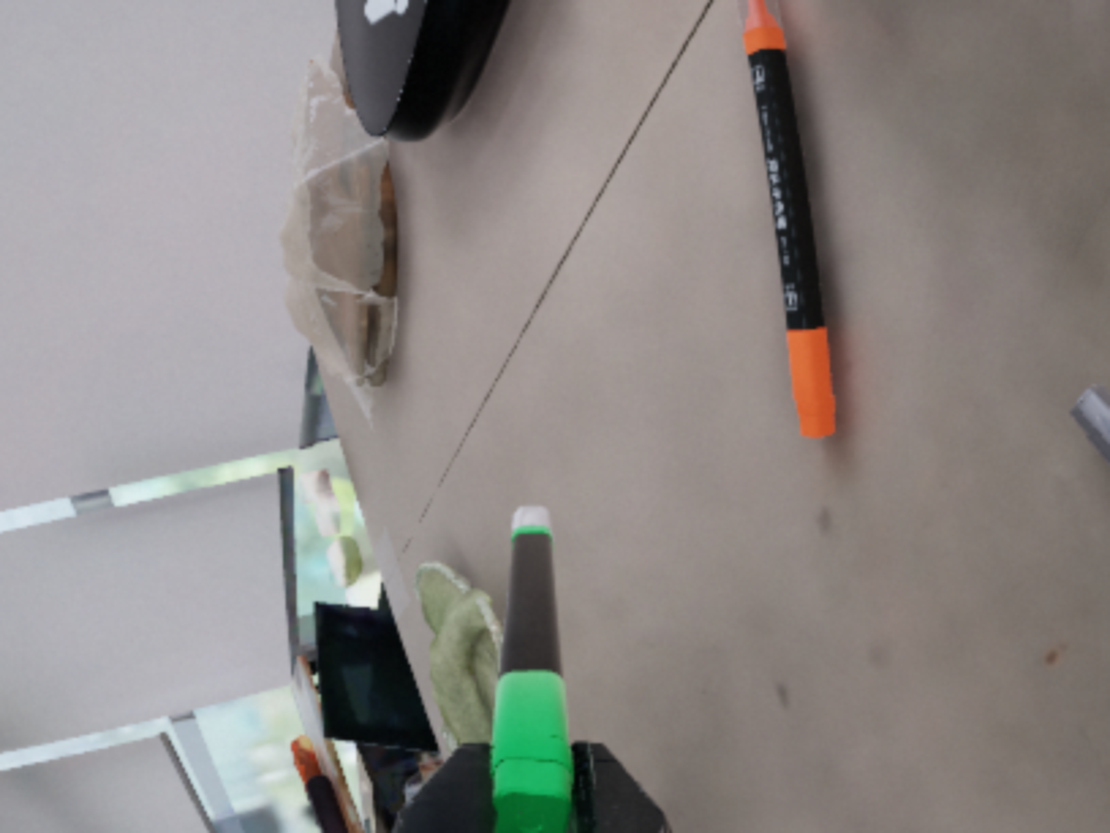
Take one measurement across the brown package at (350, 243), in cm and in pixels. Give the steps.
True size ≈ 8.4 cm
Endpoints: (280, 243), (396, 243)
Size in pixels = 396 - 280 = 116 px
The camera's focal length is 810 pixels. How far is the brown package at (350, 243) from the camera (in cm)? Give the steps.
Distance from the camera = focal length × true size / size in pixels = 810 × 8.4 / 116 = 58.7 cm
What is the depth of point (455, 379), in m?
0.53
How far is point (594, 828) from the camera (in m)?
0.08
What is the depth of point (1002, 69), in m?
0.16
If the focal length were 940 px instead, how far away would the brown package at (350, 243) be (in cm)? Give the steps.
Distance from the camera = focal length × true size / size in pixels = 940 × 8.4 / 116 = 68.1 cm
